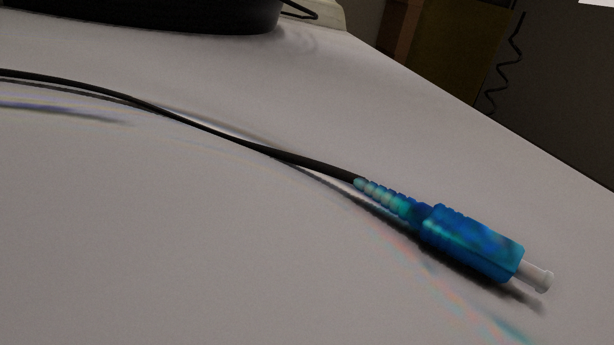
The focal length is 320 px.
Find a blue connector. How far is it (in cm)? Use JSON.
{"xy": [463, 230], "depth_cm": 7.8}
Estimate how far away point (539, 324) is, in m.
0.071
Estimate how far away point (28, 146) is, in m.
0.082
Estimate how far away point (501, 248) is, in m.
0.075
